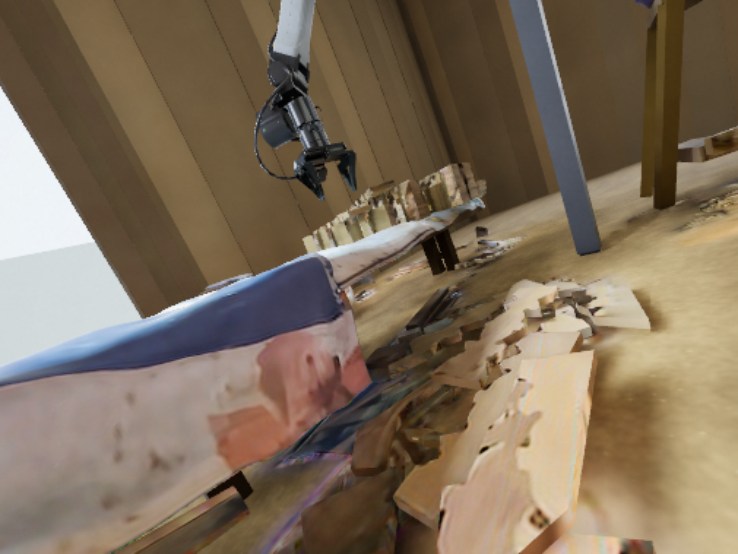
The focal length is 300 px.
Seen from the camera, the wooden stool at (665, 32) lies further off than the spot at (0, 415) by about 0.303 metres.
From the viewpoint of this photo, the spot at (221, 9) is 1.653 metres away.
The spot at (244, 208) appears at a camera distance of 1.501 metres.
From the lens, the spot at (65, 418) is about 0.201 metres away.
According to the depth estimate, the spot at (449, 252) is 1.073 metres from the camera.
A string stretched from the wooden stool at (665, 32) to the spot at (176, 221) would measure 1.536 metres.
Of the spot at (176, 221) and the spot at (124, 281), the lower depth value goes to the spot at (124, 281).
